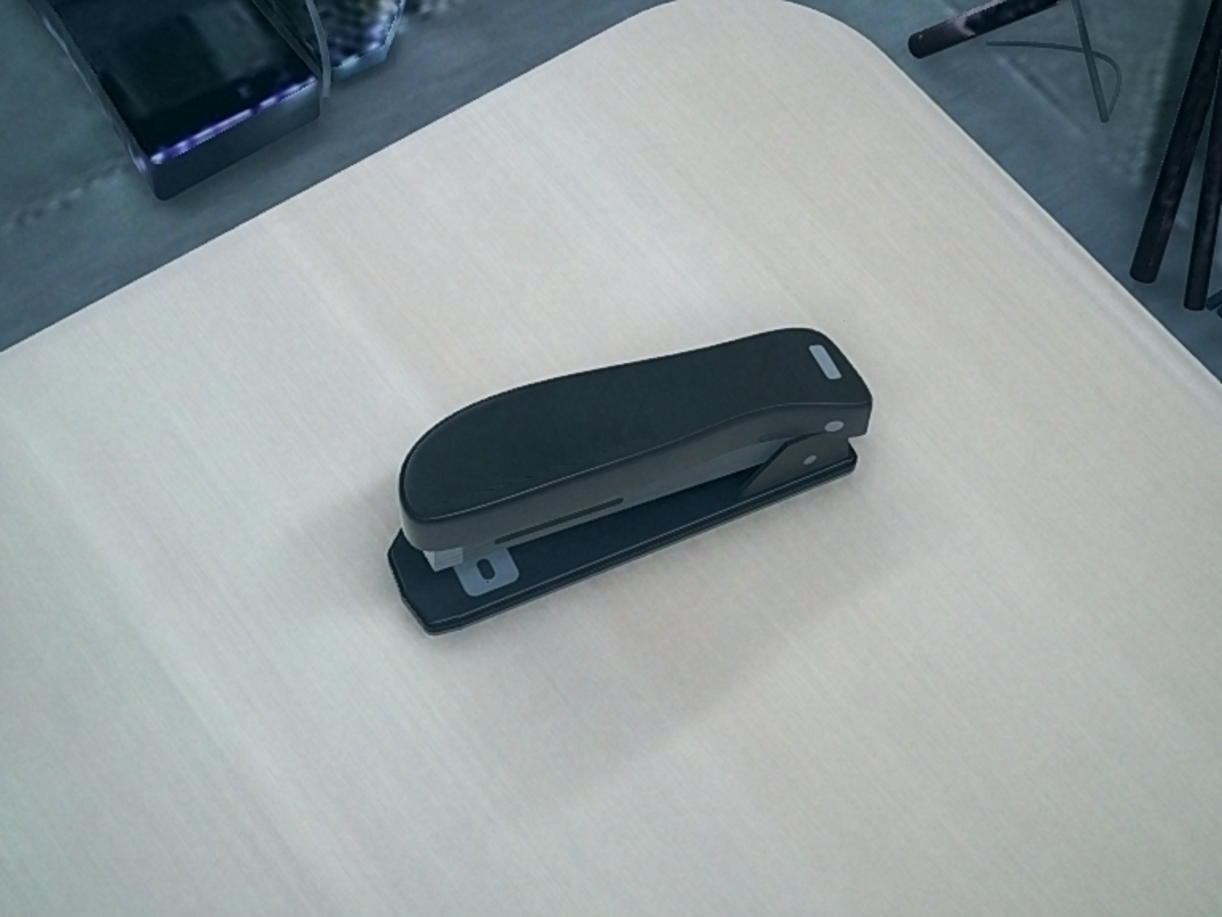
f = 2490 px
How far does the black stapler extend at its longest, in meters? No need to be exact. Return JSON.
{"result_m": 0.12}
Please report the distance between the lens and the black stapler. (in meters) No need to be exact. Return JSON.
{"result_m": 0.57}
